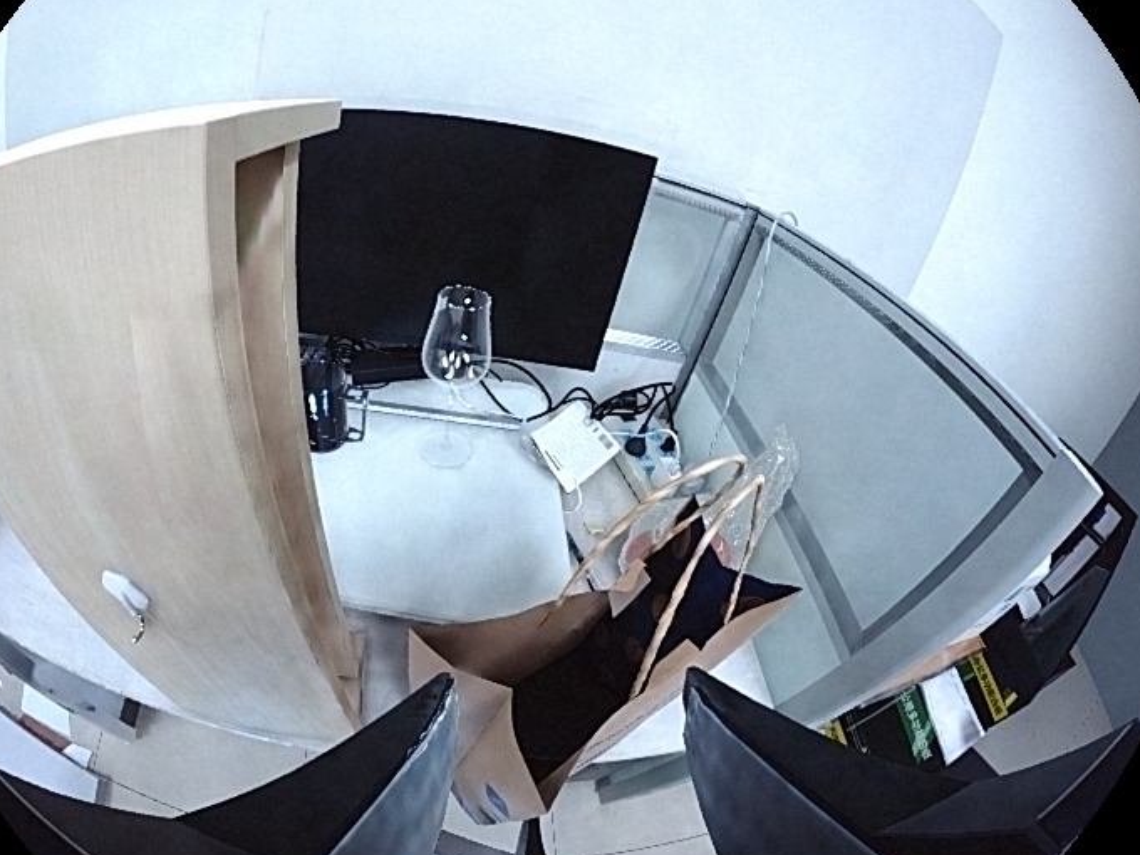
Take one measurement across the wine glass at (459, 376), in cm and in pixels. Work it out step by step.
Real size ≈ 6.2 cm
Endpoints: (427, 375), (482, 377)
Apparent size = √((482 - 427)² + (377 - 375)²) = 55 px
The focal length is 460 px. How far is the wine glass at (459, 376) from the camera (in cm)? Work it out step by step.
Distance from the camera = focal length · real size / apparent size = 460 · 6.2 / 55 = 51.9 cm
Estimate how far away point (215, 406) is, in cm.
11.0
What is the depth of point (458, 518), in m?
0.530
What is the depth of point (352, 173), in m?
0.479
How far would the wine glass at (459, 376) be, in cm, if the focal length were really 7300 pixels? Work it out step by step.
Distance from the camera = focal length · real size / apparent size = 7300 · 6.2 / 55 = 822.9 cm
